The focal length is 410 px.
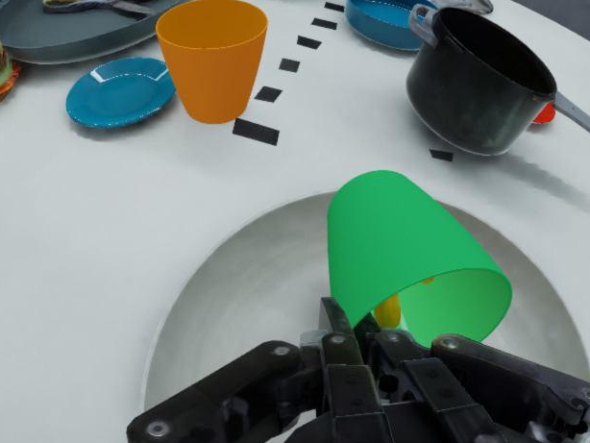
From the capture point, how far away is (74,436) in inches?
6.99

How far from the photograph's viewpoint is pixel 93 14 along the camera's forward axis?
401 millimetres

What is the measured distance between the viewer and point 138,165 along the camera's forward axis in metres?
0.285

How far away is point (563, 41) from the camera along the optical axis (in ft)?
1.719

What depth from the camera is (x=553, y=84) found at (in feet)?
0.913

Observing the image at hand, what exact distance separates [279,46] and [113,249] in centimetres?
25.9

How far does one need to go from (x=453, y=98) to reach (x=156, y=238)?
229mm

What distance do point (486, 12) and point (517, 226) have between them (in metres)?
0.394

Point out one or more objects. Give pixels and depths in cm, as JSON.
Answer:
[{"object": "black pot", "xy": [450, 90], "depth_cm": 27.8}]

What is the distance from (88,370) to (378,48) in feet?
1.287

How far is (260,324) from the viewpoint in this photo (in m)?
0.224

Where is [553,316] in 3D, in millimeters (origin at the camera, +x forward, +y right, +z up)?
(221, 164, -55)

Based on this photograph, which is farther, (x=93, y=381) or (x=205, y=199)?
(x=205, y=199)

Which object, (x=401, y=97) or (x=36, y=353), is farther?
(x=401, y=97)

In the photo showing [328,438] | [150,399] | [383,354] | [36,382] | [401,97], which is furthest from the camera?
[401,97]

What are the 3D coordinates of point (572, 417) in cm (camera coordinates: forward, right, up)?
(8.0, 7.2, -4.7)

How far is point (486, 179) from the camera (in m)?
0.315

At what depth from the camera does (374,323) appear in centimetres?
14.3
